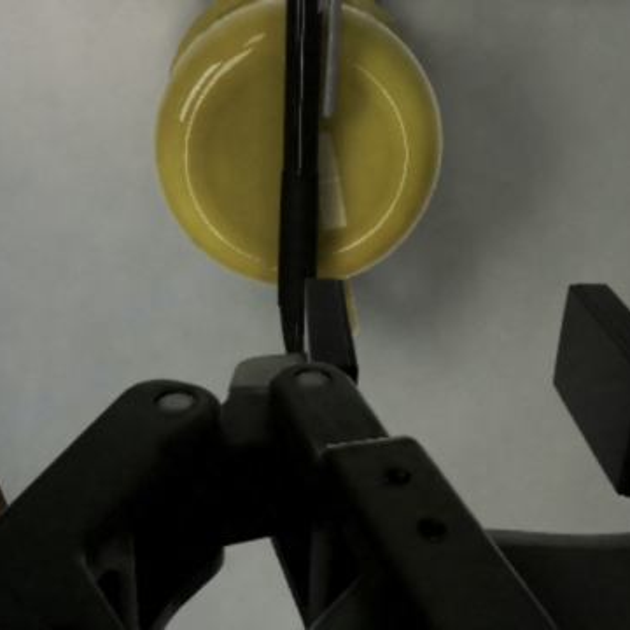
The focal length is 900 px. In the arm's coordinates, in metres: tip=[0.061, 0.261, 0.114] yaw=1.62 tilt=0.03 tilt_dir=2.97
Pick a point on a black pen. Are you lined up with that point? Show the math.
Black pen: at (300, 170)
Going straight down, the gripper lands at: (386, 181)
Error right in the picture ≈ -0.026 m
Error up in the picture ≈ 0.006 m
Picture right, in the arm's axes = (cos(yaw), sin(yaw)) = (cos(1.62), sin(1.62)) = (-0.049, 0.999)
Picture up, in the arm's axes = (-sin(yaw), cos(yaw)) = (-0.999, -0.049)
Move = error right × picture right + error up × picture up = -0.026 × (-0.049, 0.999) + 0.006 × (-0.999, -0.049) = (-0.005, -0.026) m
New position = tip + move = (0.061, 0.261) + (-0.005, -0.026) = (0.056, 0.235) m
Length of the move = √((-0.005)² + (-0.026)²) = 0.026 m
Lined up (within 0.02 m)? 0.026 ≥ 0.02, so no
